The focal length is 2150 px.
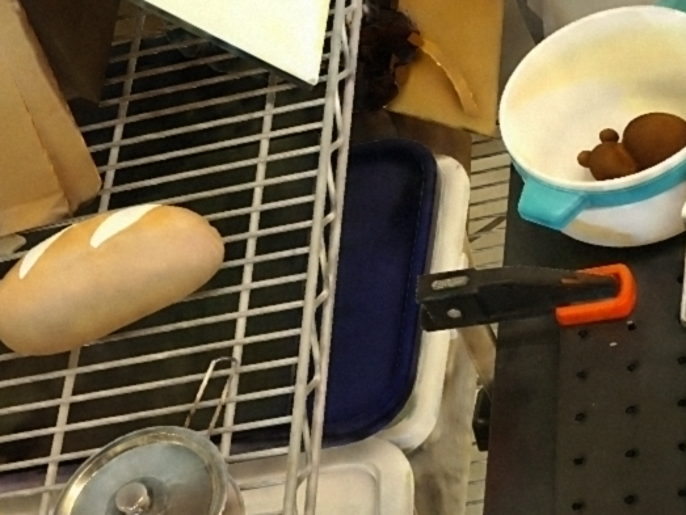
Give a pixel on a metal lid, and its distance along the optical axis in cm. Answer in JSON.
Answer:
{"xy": [160, 481], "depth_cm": 112.6}

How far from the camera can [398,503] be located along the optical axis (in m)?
1.639

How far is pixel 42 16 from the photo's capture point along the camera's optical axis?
1.343m

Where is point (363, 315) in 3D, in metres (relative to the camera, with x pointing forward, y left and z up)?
(1.728, -0.017, -0.046)

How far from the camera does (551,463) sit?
1.041m

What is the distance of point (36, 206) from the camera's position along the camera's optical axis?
1.325m

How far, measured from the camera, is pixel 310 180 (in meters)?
1.835

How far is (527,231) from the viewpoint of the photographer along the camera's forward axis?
3.750 feet

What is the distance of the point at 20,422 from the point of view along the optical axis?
1.776m

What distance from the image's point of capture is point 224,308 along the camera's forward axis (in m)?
1.774
